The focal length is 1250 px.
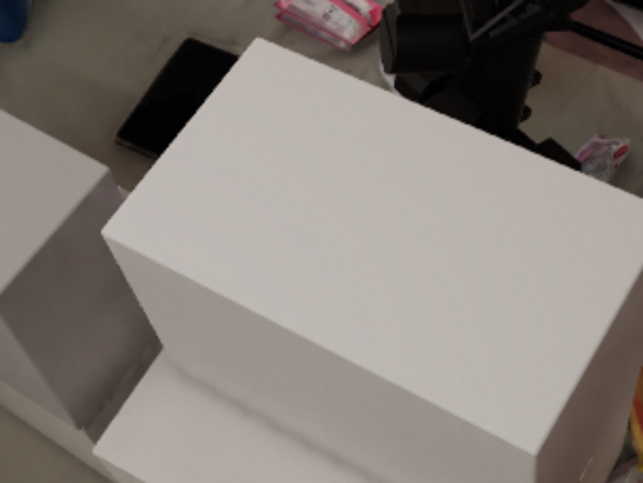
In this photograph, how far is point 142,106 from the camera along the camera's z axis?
142.9cm

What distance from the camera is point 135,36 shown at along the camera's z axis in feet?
4.929

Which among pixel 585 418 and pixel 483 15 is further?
pixel 483 15

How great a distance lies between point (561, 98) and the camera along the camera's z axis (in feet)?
4.543

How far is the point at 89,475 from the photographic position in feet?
3.955

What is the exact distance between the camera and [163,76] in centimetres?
144.7

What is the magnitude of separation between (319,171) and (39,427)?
0.515 metres

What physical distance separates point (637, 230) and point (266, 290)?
0.773ft

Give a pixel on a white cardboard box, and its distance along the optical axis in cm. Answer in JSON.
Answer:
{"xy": [523, 285], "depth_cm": 76.7}

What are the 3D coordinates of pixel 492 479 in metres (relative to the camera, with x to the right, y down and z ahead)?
(0.108, 0.151, 0.785)

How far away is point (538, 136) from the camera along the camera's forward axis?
1361 mm

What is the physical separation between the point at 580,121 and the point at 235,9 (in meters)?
0.438

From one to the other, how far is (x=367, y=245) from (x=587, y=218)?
0.458ft

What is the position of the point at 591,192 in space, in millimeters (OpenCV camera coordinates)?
(173, -31, 798)

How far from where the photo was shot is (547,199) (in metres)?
0.799

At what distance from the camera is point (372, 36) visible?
4.792ft

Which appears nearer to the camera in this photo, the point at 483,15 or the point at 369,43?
the point at 483,15
